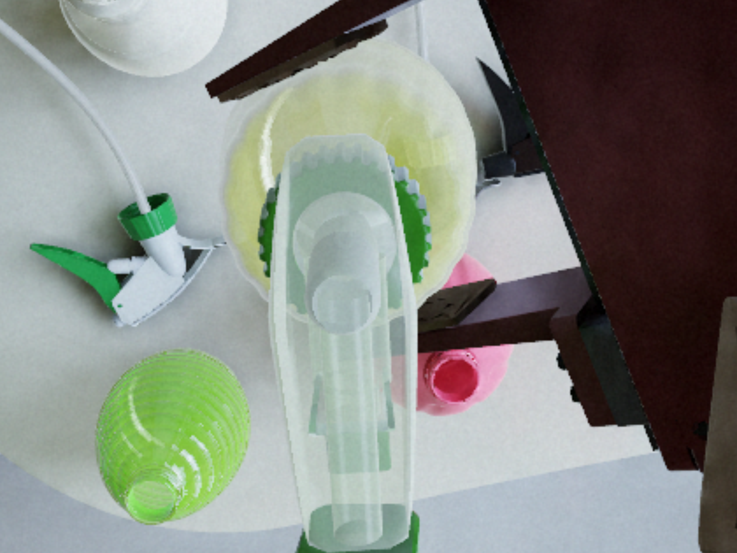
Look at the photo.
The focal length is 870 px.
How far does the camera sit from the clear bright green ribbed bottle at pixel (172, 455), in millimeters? About 429 millimeters
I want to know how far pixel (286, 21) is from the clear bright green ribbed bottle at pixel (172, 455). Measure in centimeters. About 25 centimeters
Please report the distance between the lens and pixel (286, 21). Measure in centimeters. About 50 centimeters
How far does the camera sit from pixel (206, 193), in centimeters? About 52 centimeters
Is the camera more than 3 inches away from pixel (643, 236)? Yep
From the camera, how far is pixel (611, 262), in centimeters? About 16 centimeters
